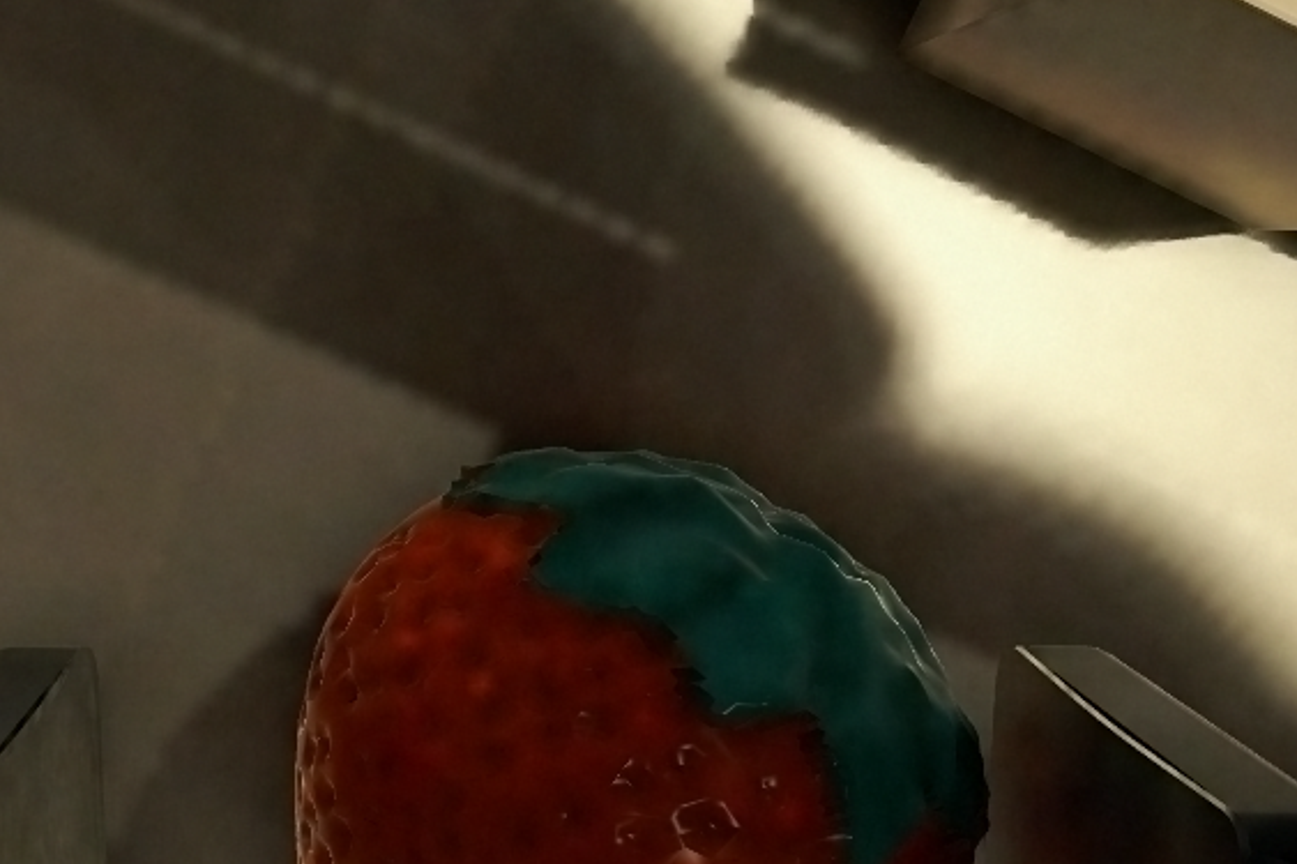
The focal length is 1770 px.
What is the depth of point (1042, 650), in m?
0.112
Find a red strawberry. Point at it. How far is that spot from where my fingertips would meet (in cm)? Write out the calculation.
Where the fingertips would meet: at (543, 778), depth ≈ 12.3 cm
Red strawberry: at (692, 782), depth ≈ 9.7 cm
Ahead = object depth - fingertip depth = 9.7 - 12.3 = -2.6 cm
Right of the fingertips ≈ 0.7 cm
Down from the fingertips ≈ -0.3 cm
Straight-line distance = √(ahead² + right² + down²) = √((-2.6)² + 0.7² + (-0.3)²) = 2.7 cm
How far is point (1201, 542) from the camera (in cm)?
13.7
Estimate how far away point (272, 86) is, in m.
0.132
